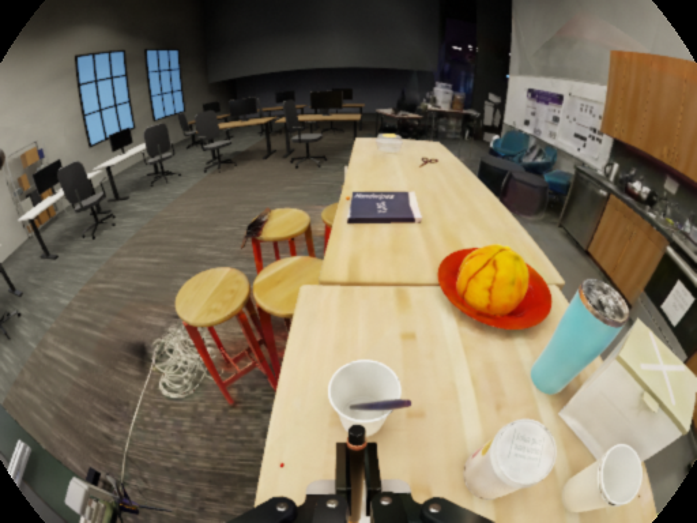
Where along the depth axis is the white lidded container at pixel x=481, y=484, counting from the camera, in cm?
About 21.0 cm.
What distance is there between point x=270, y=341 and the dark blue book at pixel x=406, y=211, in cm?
approx 73.9 cm
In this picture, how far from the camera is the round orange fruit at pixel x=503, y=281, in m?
0.413 m from the camera.
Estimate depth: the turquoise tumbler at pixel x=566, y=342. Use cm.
It's 27.4 cm away.
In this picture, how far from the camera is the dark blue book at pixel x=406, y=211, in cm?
I'd say 78.8 cm.
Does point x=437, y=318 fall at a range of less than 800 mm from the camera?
Yes.
